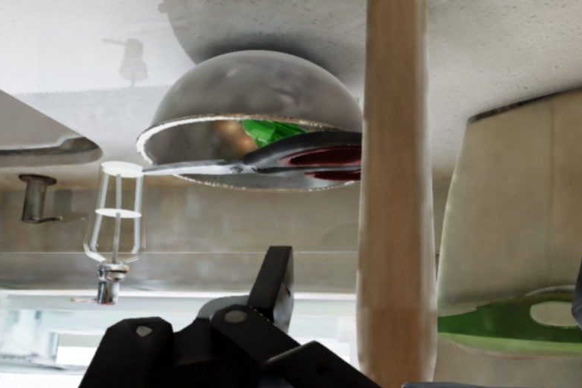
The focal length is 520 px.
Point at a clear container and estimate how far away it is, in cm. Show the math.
Pixel: (123, 239)
Edge pixels: (101, 304), (131, 163)
Apparent span = √((131 − 101)² + (304 − 163)²) = 144 px
Physical span ≈ 19.0 cm
Depth = focal length × physical span / apparent span = 520 × 19.0 / 144 = 68.6 cm
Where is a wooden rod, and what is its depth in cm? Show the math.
Pixel: (390, 315)
Edge pixels: (360, 197), (432, 197)
Apparent span = 432 − 360 = 72 px
Physical span ≈ 3.5 cm
Depth = focal length × physical span / apparent span = 520 × 3.5 / 72 = 25.3 cm
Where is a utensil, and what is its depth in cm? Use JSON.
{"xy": [335, 155], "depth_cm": 39.1}
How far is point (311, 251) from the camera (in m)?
0.773
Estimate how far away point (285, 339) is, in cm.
10.7
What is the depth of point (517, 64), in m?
0.421
